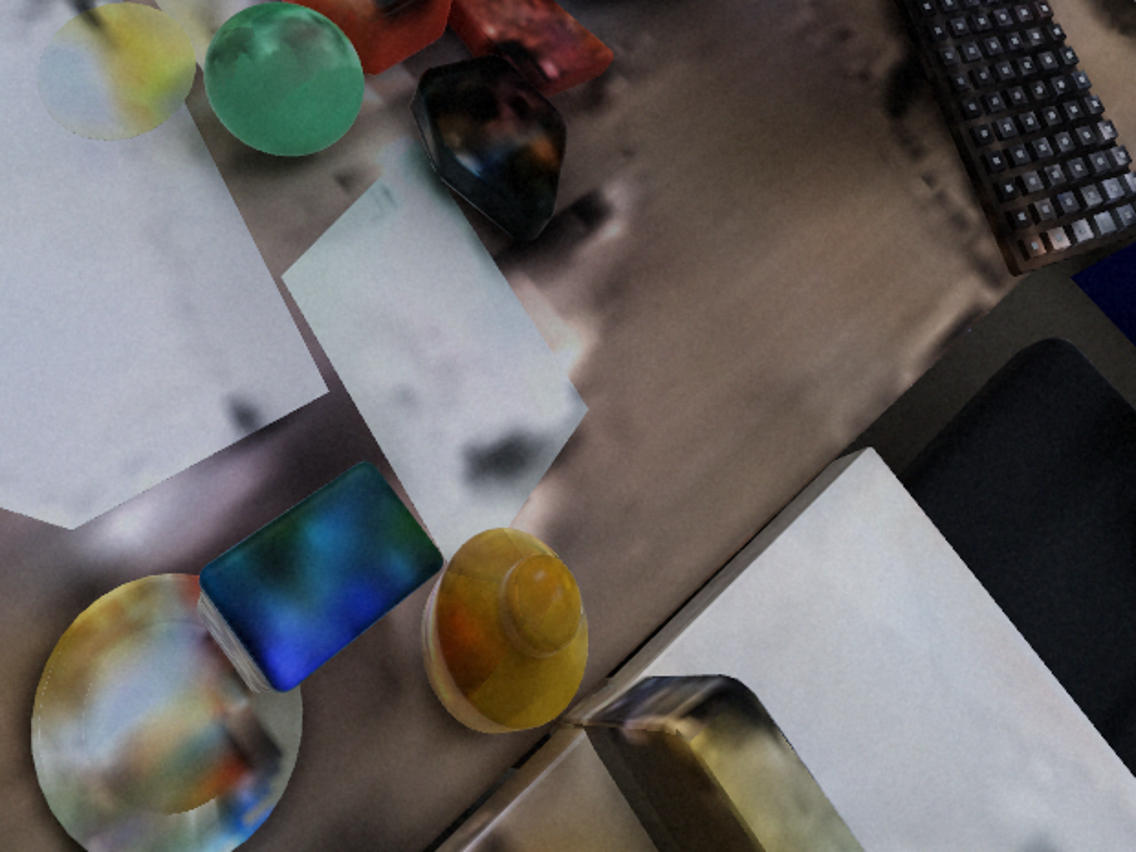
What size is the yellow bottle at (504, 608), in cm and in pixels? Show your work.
Real size ≈ 7.2 cm
Edge pixels: (504, 527), (504, 732)
Apparent size = 732 - 527 = 205 px
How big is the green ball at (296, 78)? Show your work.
Real size ≈ 7.1 cm
Edge pixels: (203, 78), (364, 78)
Apparent size = 364 - 203 = 161 px
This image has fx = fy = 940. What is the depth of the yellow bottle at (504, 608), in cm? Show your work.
Depth = focal length * real size / apparent size = 940 * 7.2 / 205 = 33.0 cm
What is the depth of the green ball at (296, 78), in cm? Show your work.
Depth = focal length * real size / apparent size = 940 * 7.1 / 161 = 41.5 cm
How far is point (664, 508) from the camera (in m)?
0.439
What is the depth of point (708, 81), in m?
0.546
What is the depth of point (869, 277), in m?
0.521
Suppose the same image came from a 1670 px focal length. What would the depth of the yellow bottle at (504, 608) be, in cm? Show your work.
Depth = focal length * real size / apparent size = 1670 * 7.2 / 205 = 58.7 cm
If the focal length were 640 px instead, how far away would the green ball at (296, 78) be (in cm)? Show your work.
Depth = focal length * real size / apparent size = 640 * 7.1 / 161 = 28.2 cm
